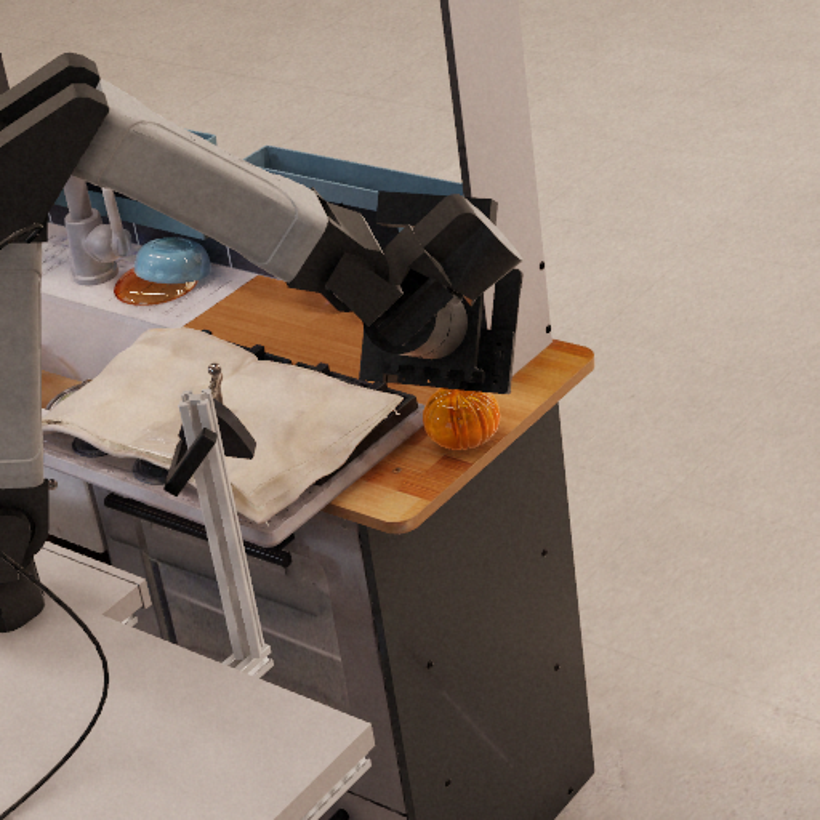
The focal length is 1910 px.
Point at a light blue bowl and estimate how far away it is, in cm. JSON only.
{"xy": [181, 257], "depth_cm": 191.9}
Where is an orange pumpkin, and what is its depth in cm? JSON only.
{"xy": [460, 430], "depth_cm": 158.7}
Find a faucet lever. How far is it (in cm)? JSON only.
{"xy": [122, 241], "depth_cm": 193.3}
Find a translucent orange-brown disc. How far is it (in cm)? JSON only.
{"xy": [128, 293], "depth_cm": 191.9}
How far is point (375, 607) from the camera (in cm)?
162.3
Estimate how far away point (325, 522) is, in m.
1.605
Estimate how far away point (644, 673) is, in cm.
215.2
